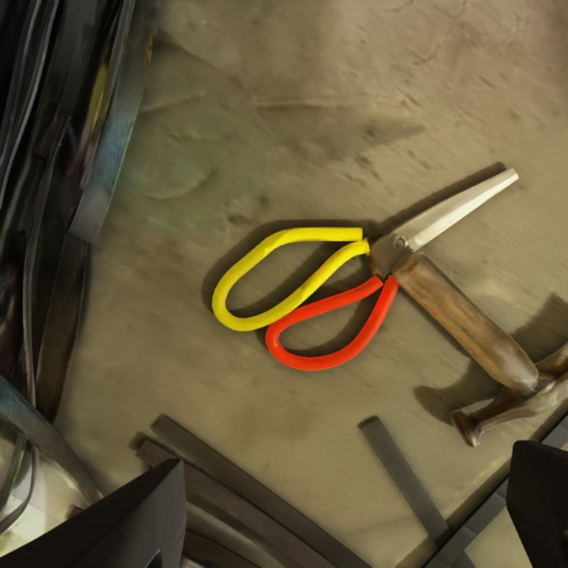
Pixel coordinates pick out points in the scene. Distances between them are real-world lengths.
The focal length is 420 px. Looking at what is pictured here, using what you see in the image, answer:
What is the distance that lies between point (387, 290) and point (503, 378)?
98mm

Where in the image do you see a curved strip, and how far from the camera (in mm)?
(43, 430), 291 mm

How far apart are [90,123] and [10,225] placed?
0.084m

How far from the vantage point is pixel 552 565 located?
0.210ft

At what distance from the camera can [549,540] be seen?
0.213 ft

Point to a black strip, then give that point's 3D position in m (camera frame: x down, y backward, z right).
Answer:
[454,543], at (0.208, -0.334, 0.137)

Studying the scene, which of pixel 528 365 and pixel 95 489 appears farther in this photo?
pixel 95 489

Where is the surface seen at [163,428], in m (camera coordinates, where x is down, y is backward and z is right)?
(0.109, -0.313, -0.091)

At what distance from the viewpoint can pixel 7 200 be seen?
260mm

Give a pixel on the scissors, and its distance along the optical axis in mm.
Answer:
(407, 237), 278 mm

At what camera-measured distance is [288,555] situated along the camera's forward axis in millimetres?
341

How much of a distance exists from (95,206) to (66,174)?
0.032m

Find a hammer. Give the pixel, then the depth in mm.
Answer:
(531, 390), 285 mm

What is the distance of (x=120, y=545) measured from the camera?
0.047m

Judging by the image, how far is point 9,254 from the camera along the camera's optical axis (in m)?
0.273

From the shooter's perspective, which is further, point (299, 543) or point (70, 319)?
point (299, 543)

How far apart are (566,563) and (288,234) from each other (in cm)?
22.9

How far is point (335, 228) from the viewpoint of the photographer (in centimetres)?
27.5

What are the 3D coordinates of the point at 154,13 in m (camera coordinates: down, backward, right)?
(-0.156, -0.240, -0.075)

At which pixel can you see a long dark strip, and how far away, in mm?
[236,505], 327 mm

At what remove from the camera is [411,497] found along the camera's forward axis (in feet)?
1.079

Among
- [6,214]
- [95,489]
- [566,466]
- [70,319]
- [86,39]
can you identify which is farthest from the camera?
[95,489]
